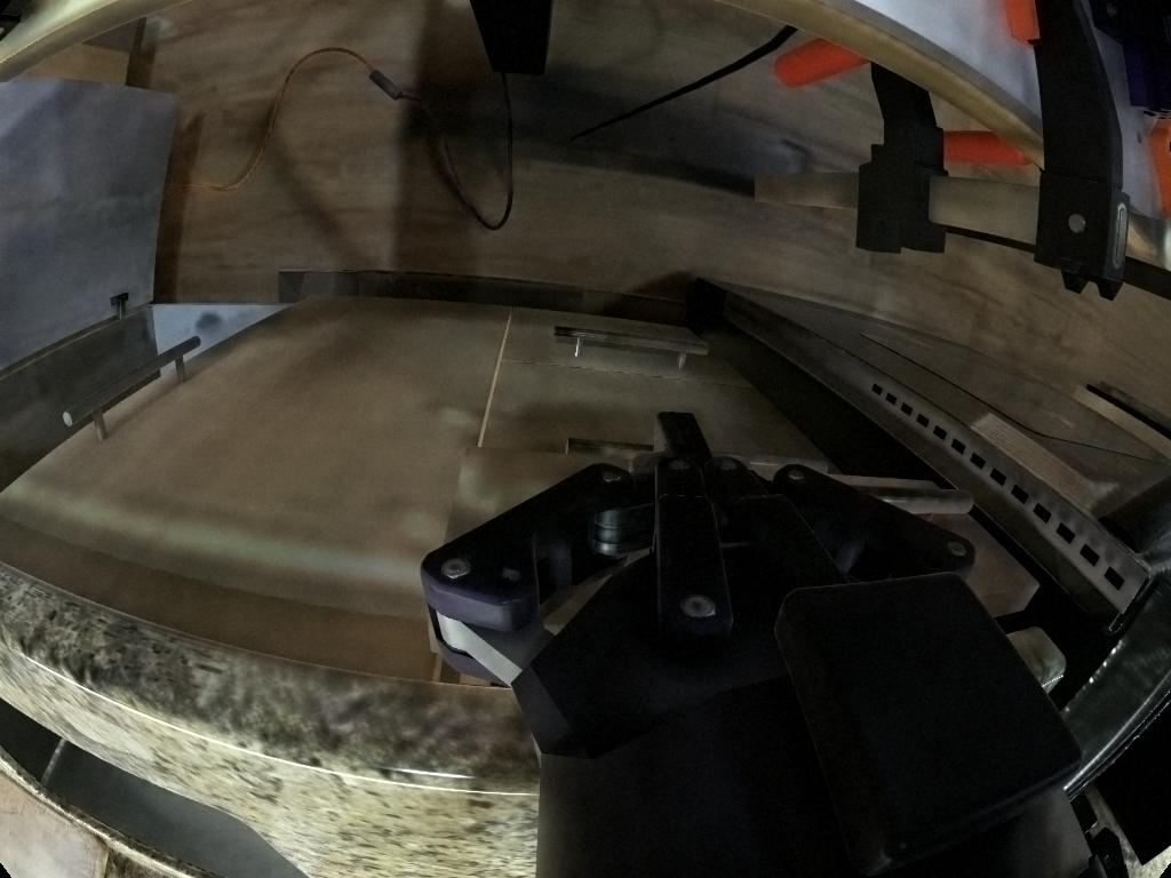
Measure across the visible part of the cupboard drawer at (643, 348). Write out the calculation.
Real size ≈ 29.6 cm
Edges: (507, 333), (721, 357)
Size in the image = √((721 − 507)² + (357 − 333)²) = 215 px
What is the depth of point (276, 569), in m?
0.202
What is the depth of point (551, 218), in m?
0.833
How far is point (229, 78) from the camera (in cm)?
61.4
